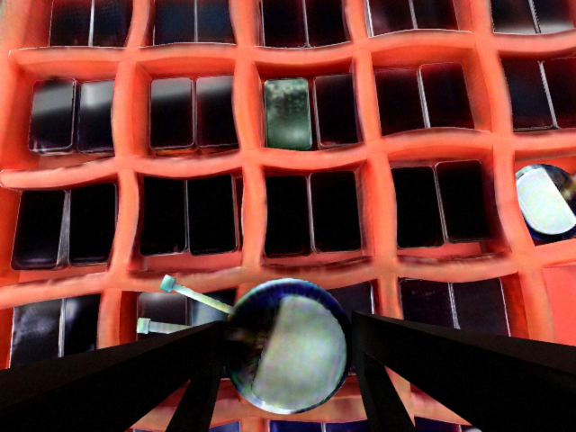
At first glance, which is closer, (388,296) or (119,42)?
(388,296)

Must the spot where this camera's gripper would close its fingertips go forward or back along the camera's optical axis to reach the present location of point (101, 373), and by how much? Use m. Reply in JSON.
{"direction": "back", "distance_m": 0.055}

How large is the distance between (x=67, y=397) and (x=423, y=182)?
0.147 m

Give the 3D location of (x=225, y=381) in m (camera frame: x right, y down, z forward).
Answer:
(-0.032, 0.084, 0.130)

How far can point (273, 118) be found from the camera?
0.459 feet

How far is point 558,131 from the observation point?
5.02 inches

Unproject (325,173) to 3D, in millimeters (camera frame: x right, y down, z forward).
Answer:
(20, -23, 135)

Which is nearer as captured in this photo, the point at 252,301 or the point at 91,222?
the point at 252,301

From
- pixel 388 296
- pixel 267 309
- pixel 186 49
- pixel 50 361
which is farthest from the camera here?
pixel 186 49

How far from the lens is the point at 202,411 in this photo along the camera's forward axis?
6.5 cm

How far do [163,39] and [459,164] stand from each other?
0.181 metres

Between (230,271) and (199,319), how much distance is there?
3.0 centimetres

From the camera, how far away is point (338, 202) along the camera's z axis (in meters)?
0.132

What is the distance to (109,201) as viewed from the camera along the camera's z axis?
0.134 m

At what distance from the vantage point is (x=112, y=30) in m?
0.150

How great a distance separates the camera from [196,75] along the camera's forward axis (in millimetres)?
151

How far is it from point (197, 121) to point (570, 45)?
0.205 m

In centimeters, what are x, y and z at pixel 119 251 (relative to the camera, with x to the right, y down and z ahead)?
(-8.2, 1.7, 12.3)

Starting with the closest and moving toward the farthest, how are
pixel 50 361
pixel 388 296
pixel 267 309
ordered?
pixel 50 361, pixel 267 309, pixel 388 296

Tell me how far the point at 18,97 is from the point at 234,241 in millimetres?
143

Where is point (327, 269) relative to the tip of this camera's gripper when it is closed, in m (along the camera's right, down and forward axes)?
(0.018, -0.015, 0.033)

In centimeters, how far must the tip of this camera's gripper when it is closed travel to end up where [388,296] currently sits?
5.5

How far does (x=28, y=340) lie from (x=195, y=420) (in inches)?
4.77

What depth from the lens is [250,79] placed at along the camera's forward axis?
0.442 ft

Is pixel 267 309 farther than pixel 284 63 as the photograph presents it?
No

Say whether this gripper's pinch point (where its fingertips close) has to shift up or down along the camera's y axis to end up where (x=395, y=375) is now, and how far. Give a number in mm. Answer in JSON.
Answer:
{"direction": "down", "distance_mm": 29}

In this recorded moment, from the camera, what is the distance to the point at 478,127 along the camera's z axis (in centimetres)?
13.7
